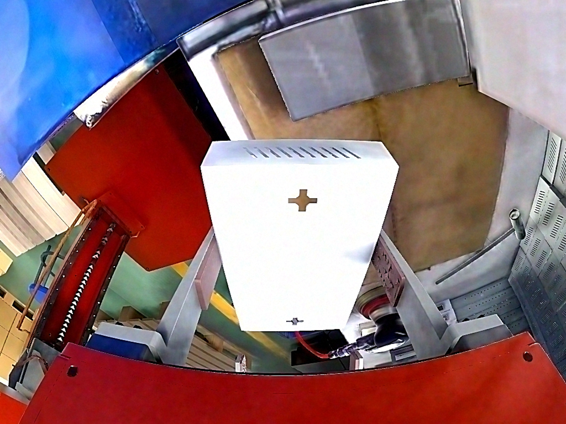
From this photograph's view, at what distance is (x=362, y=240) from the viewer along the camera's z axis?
0.486ft

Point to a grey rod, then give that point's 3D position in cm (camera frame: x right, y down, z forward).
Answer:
(518, 224), at (39.6, 2.2, 33.3)

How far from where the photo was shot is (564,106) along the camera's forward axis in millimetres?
99

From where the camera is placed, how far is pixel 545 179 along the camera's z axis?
280mm

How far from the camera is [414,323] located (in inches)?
4.00

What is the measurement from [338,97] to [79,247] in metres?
0.696

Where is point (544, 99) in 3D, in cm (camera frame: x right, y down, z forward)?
(18.6, -8.0, 11.5)

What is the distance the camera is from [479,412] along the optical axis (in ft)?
0.140

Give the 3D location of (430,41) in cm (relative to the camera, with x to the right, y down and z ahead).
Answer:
(11.8, -13.7, 16.3)

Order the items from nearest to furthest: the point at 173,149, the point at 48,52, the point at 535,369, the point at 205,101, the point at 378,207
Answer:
the point at 535,369, the point at 378,207, the point at 48,52, the point at 173,149, the point at 205,101

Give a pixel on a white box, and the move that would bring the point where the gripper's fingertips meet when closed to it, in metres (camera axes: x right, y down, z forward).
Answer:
(274, 245), offset (-0.013, 0.001, -0.019)

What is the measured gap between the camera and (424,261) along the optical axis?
16.15 inches

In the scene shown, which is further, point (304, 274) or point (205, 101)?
point (205, 101)

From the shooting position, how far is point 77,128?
31.72 inches

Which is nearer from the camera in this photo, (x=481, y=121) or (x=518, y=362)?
(x=518, y=362)

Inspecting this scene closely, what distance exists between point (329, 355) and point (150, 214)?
2.067ft

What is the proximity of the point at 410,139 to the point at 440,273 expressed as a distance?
313 mm

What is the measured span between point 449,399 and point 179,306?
0.326 ft

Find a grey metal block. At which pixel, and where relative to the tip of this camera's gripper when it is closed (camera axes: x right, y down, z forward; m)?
[377,34], offset (0.063, -0.152, -0.003)

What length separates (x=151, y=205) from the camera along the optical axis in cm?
72.7
